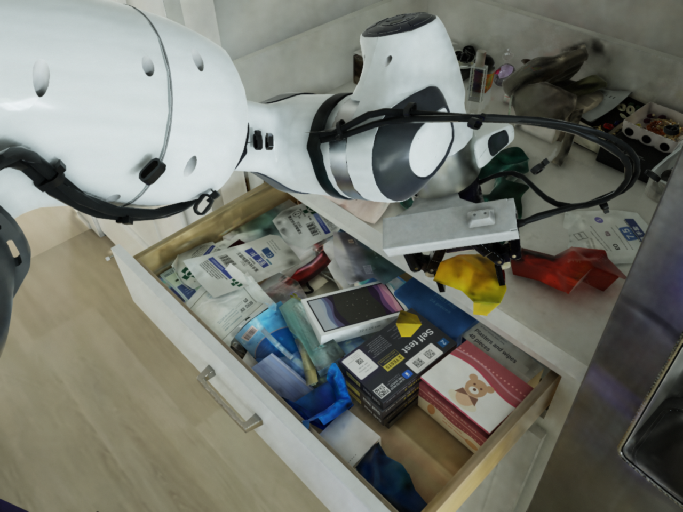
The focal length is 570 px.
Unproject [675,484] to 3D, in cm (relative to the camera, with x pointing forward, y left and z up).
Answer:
(64.9, -37.8, -25.8)

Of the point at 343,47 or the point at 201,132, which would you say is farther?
the point at 343,47

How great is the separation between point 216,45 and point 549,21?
1.13 m

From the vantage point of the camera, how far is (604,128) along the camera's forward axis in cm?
114.4

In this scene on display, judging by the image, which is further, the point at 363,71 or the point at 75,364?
the point at 75,364

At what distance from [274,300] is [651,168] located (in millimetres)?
745

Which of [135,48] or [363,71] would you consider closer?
[135,48]

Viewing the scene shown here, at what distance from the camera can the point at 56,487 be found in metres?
1.64

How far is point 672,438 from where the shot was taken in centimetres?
69.1

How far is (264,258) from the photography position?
1.16m

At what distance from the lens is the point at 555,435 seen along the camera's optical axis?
38.34 inches

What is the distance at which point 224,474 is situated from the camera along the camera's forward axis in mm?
1652

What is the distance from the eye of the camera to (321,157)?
50.1 centimetres

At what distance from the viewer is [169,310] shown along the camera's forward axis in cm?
100.2

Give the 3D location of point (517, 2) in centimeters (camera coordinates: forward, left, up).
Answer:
(130.3, -40.1, 57.5)

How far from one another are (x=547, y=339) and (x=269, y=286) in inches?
21.40

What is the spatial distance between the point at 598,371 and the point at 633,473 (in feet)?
0.45
